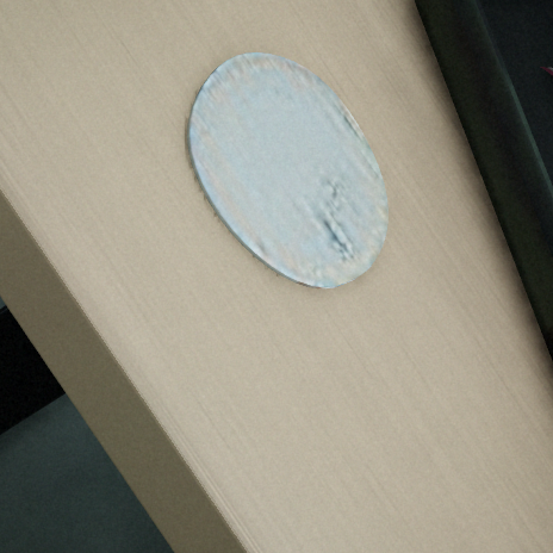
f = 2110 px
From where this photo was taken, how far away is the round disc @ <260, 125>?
Close to 24.5 in.

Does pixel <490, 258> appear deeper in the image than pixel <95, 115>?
yes

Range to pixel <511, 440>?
25.3 in from the camera.

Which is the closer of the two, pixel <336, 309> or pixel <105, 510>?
Pixel <336, 309> sits closer.

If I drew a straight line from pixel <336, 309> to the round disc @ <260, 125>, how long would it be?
About 2.3 in apart.

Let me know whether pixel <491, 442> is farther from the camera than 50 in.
no

